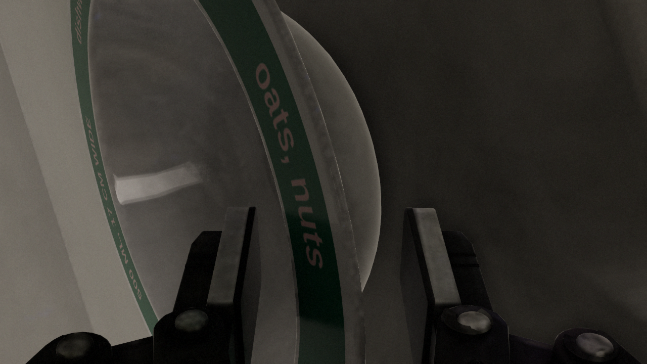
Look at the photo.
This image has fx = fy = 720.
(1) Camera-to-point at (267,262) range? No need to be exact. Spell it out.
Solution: twenty-four centimetres
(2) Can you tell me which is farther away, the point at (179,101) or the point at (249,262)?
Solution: the point at (179,101)
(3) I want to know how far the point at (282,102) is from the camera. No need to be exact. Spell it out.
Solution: thirteen centimetres
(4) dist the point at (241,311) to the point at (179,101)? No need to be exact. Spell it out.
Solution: twelve centimetres
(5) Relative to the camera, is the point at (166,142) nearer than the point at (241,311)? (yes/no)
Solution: no
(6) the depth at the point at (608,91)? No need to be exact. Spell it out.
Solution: thirteen centimetres
